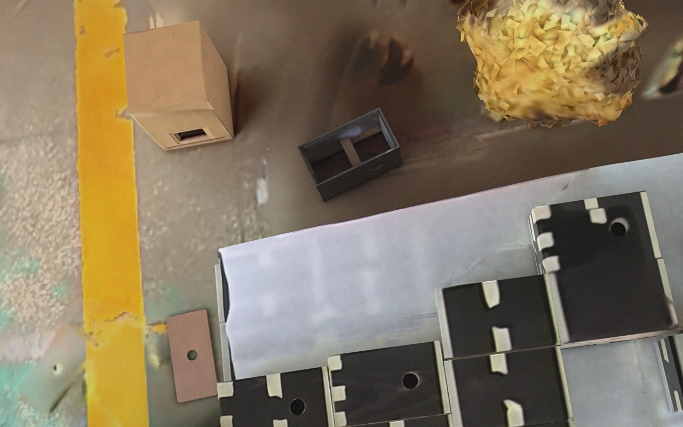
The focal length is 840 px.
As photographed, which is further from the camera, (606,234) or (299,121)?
(299,121)

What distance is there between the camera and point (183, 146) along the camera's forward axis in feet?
7.020

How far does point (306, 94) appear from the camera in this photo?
2145 millimetres

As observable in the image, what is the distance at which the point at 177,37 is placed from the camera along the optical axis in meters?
1.938

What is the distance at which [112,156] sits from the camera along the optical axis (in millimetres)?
2164

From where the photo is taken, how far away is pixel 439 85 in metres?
2.108

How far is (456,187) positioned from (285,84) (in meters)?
0.517

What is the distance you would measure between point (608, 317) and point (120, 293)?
1.156m

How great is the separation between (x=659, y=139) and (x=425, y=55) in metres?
0.605

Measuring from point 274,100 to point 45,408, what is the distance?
0.936 metres

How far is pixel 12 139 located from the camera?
87.07 inches

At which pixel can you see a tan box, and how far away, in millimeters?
[168, 59], 1926 millimeters

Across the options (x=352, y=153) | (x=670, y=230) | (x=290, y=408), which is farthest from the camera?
(x=352, y=153)

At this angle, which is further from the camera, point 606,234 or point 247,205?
point 247,205

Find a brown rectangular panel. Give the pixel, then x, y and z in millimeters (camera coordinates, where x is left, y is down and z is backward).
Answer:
[187,338], at (369, 299, -2005)

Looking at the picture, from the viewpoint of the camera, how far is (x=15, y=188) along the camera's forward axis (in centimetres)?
217.3

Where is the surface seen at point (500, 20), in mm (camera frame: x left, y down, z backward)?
(-363, -440, -1917)

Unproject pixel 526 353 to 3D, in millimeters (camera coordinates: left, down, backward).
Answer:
(-343, 259, -1555)

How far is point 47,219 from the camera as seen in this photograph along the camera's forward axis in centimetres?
213.9
